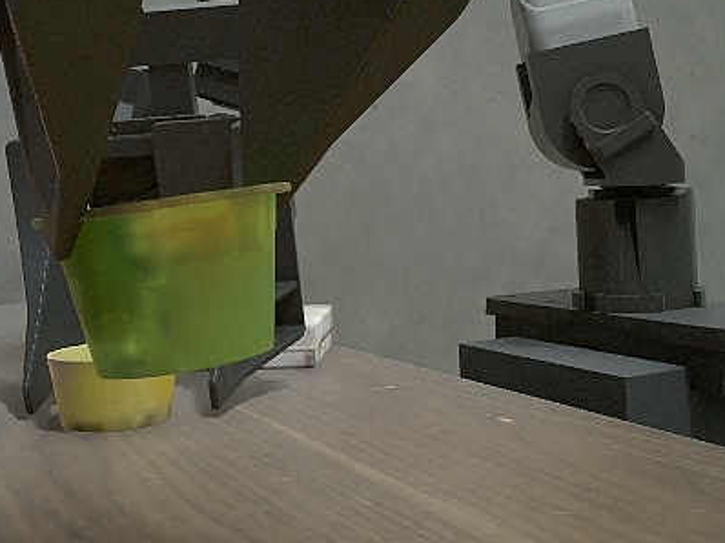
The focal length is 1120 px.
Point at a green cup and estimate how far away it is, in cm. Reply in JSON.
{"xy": [159, 288], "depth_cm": 22.5}
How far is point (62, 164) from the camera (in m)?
0.20
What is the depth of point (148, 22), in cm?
51.9
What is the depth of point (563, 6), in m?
0.57
